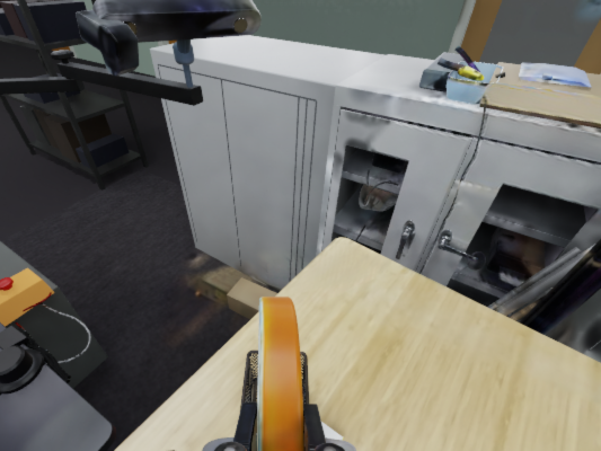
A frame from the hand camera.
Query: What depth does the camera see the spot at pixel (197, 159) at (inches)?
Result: 54.0
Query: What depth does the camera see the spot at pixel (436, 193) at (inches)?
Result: 35.4
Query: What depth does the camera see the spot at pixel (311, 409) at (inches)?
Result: 5.7
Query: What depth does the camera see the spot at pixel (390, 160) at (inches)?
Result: 41.2
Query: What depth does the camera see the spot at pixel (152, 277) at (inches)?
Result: 65.1
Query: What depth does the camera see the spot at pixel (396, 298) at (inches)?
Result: 18.3
